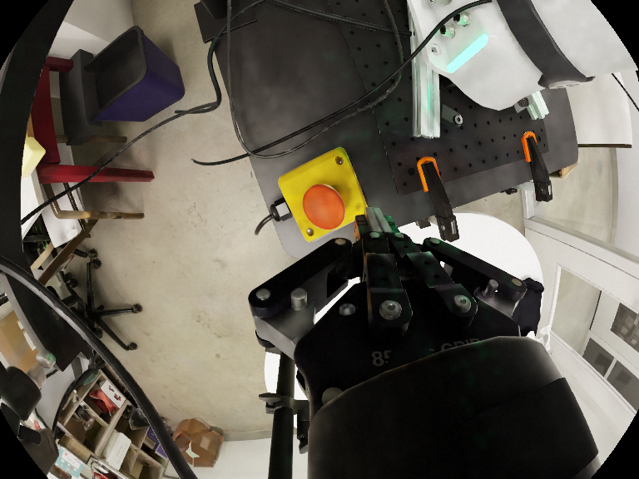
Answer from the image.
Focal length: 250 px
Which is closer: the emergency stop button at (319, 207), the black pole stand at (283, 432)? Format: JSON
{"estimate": "emergency stop button"}

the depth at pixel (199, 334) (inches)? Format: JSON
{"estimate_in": 52.6}

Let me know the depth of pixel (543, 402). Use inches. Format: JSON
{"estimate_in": 0.9}

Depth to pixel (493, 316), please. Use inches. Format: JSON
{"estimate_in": 2.9}

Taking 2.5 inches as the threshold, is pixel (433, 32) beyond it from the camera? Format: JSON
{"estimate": true}

